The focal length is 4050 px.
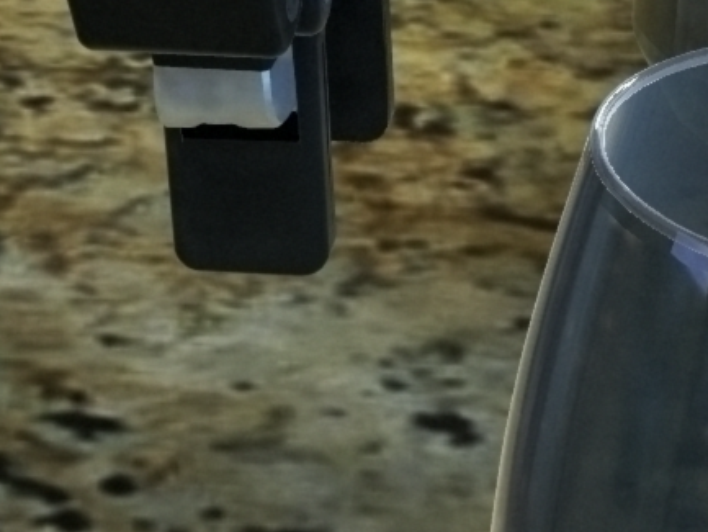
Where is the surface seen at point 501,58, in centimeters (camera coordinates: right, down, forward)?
(2.5, -3.6, 69.6)

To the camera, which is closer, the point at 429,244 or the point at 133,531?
the point at 133,531

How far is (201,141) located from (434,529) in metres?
0.06

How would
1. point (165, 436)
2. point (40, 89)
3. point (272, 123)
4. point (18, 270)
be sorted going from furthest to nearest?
point (40, 89) > point (18, 270) > point (165, 436) > point (272, 123)

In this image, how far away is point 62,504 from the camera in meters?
0.56

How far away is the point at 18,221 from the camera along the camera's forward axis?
63.1 cm

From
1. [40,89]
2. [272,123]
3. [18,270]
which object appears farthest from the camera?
[40,89]

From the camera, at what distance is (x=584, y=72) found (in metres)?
0.69

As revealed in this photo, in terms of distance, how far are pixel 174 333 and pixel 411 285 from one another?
4.0cm

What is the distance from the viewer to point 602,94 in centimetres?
68.5

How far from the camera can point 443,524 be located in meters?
0.56

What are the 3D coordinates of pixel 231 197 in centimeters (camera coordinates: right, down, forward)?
(-1.7, -0.9, 55.4)

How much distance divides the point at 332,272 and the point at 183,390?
4.5 centimetres

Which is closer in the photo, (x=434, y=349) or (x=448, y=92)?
(x=434, y=349)

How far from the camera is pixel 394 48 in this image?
0.70m

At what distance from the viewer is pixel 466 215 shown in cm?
64.1

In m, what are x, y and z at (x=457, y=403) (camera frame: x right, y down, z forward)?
(0.015, 0.020, 0.586)

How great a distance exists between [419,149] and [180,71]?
133 millimetres

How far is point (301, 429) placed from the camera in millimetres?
577

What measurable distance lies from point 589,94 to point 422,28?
3.7 centimetres

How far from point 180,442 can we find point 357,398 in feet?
0.10

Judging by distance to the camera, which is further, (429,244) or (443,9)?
(443,9)

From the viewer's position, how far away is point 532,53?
0.70 meters
